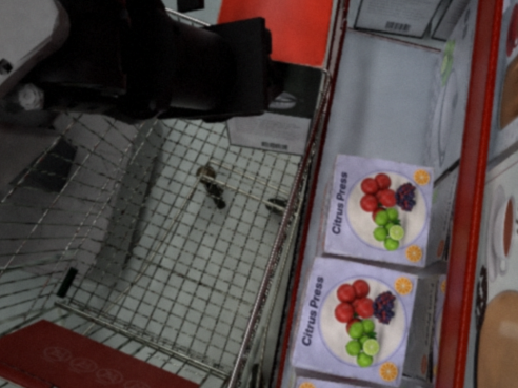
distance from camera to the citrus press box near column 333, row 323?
20.4 inches

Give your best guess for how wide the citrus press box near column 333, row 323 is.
4.6 inches

